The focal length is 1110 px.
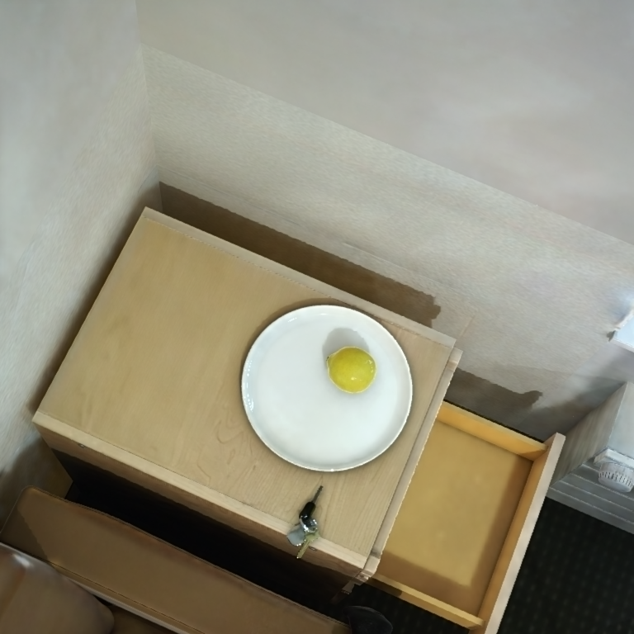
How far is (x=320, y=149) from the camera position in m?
1.61

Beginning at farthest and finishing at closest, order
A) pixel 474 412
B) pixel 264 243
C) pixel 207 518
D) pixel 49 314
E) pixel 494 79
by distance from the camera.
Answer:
pixel 474 412 → pixel 264 243 → pixel 207 518 → pixel 49 314 → pixel 494 79

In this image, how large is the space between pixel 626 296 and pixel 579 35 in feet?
1.89

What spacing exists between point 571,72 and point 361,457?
71.5cm

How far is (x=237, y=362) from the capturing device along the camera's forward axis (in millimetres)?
1744

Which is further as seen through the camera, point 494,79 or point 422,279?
point 422,279

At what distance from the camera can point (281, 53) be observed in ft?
4.66

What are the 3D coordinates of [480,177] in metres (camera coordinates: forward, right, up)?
(1.500, 0.220, 0.188)

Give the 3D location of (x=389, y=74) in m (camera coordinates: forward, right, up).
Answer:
(1.365, 0.089, 0.297)

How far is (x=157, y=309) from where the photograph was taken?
1763 mm

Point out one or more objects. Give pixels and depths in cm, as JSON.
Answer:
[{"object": "white plate", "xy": [314, 421], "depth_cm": 171.7}, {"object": "yellow lemon", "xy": [358, 369], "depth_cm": 168.5}, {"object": "keys", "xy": [305, 530], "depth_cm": 165.6}]

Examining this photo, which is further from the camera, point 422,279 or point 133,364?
point 422,279

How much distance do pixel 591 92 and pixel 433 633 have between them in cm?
144.0

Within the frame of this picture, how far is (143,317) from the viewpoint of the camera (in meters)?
1.76

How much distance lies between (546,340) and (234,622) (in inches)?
27.76

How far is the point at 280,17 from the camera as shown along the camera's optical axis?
134.9cm

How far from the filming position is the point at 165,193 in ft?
6.53

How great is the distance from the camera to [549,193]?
57.64 inches
